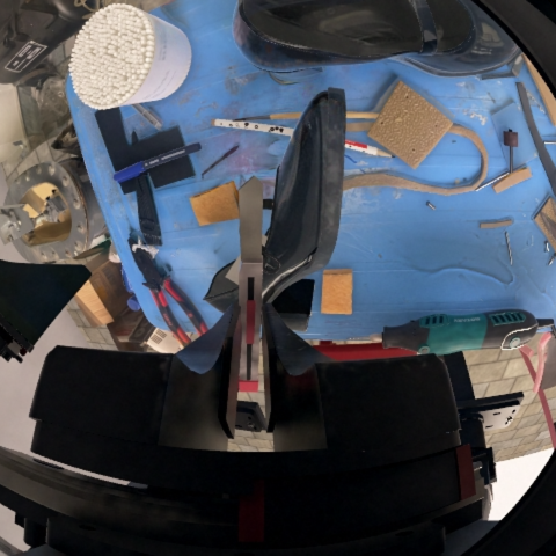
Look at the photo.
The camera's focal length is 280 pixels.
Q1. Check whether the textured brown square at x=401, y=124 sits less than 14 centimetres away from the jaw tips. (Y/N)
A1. N

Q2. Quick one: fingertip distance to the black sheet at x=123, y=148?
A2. 27.1 centimetres

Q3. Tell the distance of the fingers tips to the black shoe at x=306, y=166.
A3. 9.5 centimetres

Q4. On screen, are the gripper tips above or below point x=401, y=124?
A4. below

